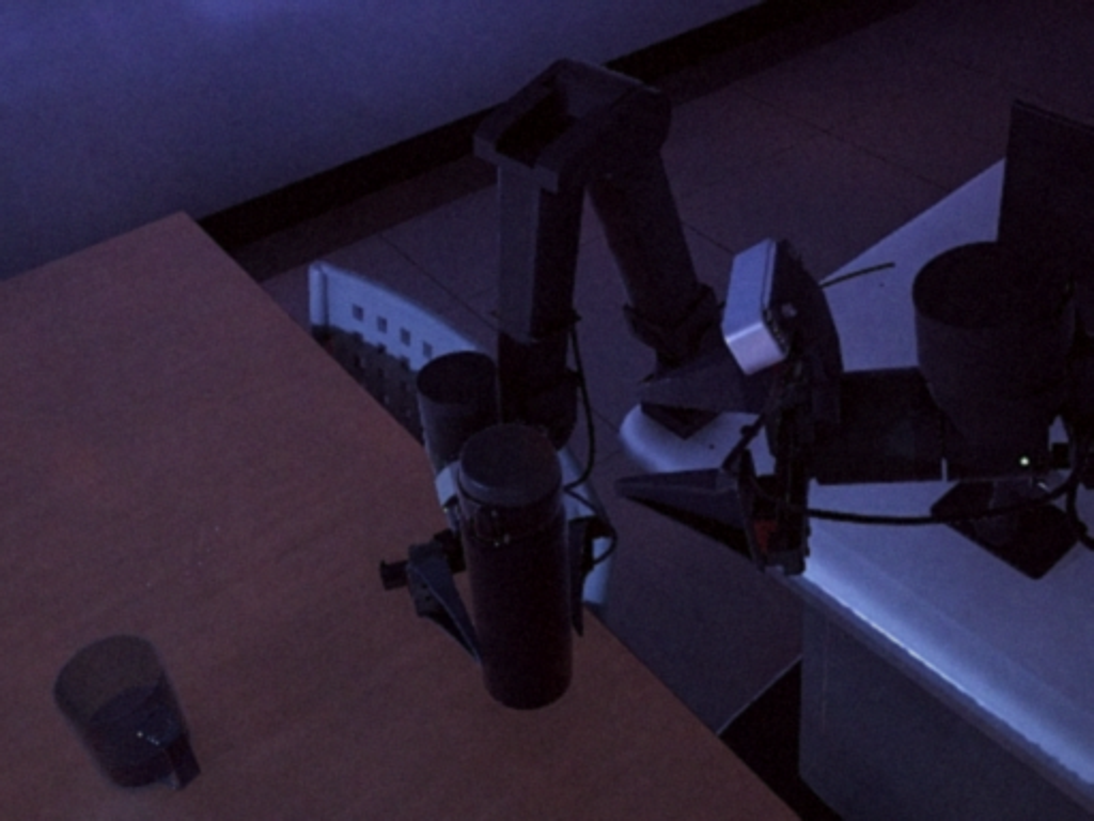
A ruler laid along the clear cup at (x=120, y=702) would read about twelve centimetres.
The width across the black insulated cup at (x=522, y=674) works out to six centimetres.
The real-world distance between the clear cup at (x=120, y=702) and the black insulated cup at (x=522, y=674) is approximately thirty-three centimetres.
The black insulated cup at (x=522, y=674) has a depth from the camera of seventy-four centimetres.
